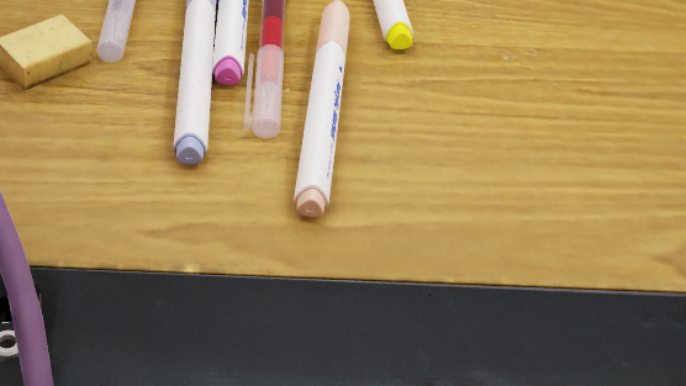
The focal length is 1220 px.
- Planning a pinch grasp on the peach-capped marker pen at pixel (322, 162): how wide is it in mm? Answer in a sentence.
- It measures about 13mm.
